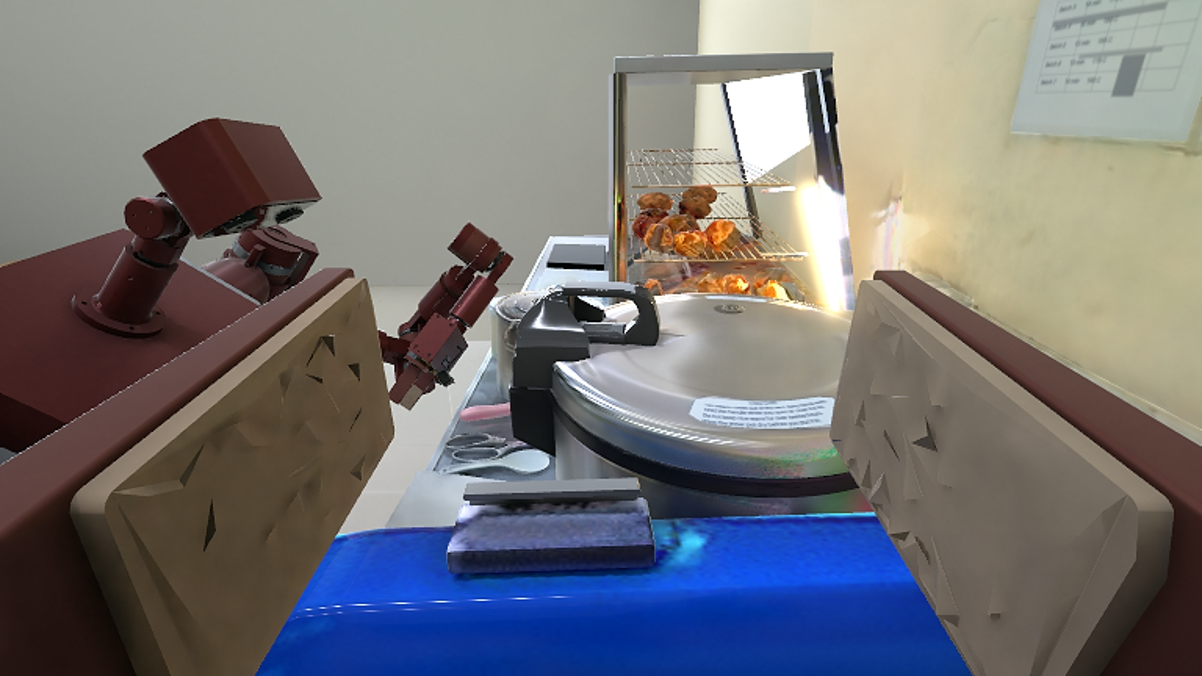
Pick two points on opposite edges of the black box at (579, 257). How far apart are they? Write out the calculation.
Actual size ≈ 20.8 cm
Edge pixels: (549, 257), (605, 257)
Size in pixels = 605 − 549 = 56 px
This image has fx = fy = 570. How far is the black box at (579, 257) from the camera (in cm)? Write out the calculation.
Distance from the camera = focal length × actual size ÷ size in pixels = 570 × 20.8 ÷ 56 = 211.7 cm
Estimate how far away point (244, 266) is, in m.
0.811
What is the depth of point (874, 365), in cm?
6.2
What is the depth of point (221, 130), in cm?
43.2
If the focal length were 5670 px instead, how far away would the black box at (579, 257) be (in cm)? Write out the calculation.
Distance from the camera = focal length × actual size ÷ size in pixels = 5670 × 20.8 ÷ 56 = 2106.0 cm
